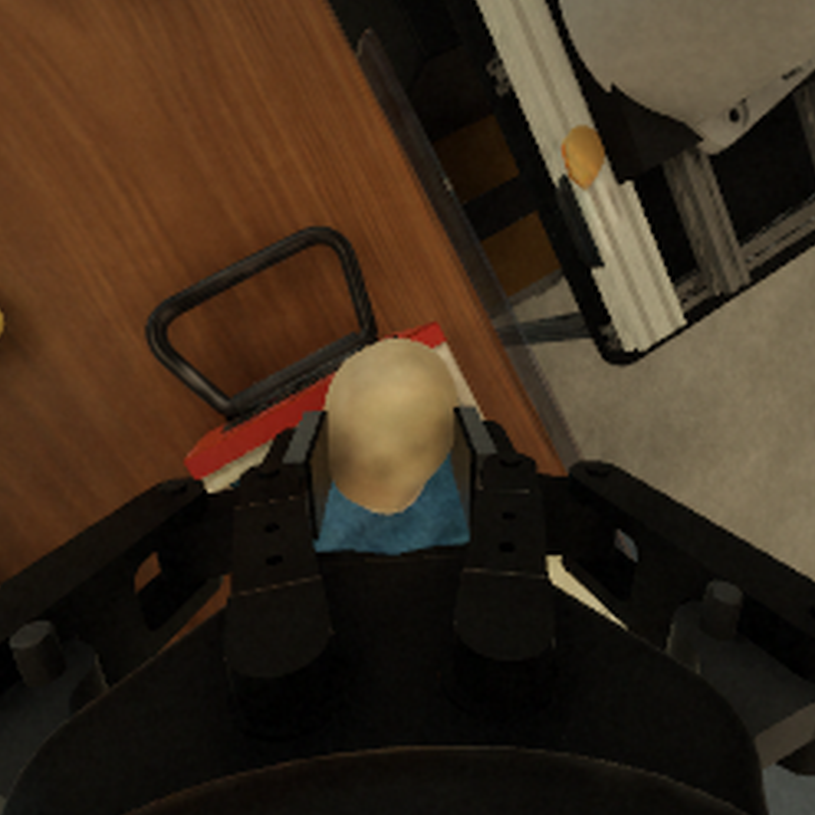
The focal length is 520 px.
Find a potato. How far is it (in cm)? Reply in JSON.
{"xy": [372, 448], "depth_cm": 14.7}
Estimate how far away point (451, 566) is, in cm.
8.4
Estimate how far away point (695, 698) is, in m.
0.06
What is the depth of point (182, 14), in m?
0.25
